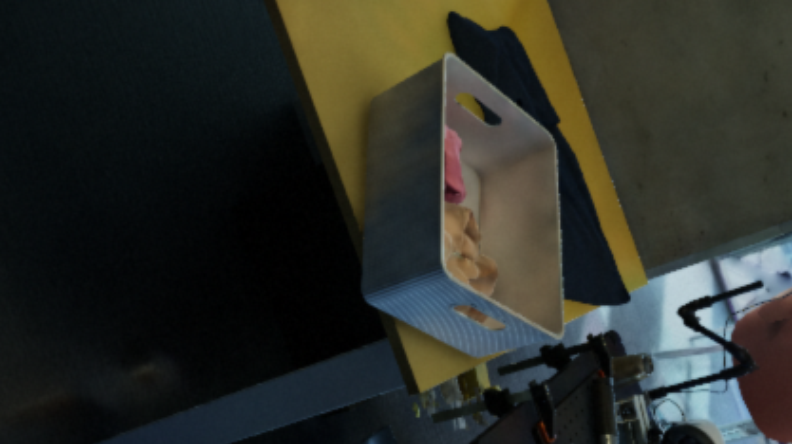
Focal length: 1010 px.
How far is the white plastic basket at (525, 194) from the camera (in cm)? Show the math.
Real size ≈ 44.1 cm
Edges: (462, 61), (462, 350)
Size in pixels = 350 - 61 = 289 px
Distance from the camera = focal length × real size / size in pixels = 1010 × 44.1 / 289 = 154.1 cm
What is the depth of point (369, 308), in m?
2.23
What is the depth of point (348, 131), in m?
1.51
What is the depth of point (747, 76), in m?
2.06
